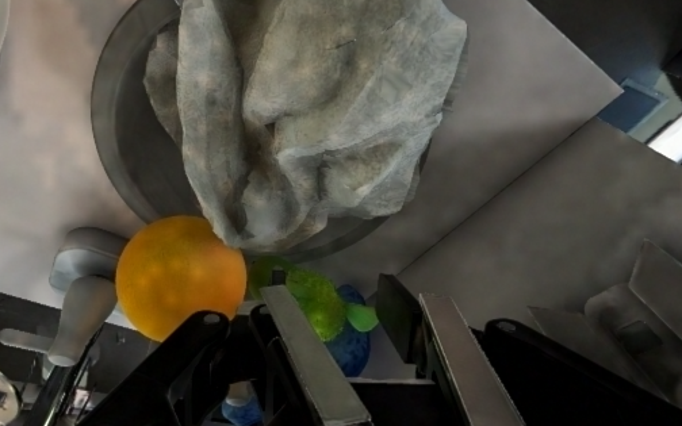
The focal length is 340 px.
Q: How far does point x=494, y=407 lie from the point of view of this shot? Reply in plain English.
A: The camera depth at point x=494, y=407 is 7.4 centimeters.
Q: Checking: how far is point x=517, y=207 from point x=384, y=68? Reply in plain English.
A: Measured in 3D, the distance from point x=517, y=207 to point x=384, y=68 is 12.6 centimeters.
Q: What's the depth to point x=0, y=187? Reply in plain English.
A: The camera sees point x=0, y=187 at a depth of 14.8 centimeters.
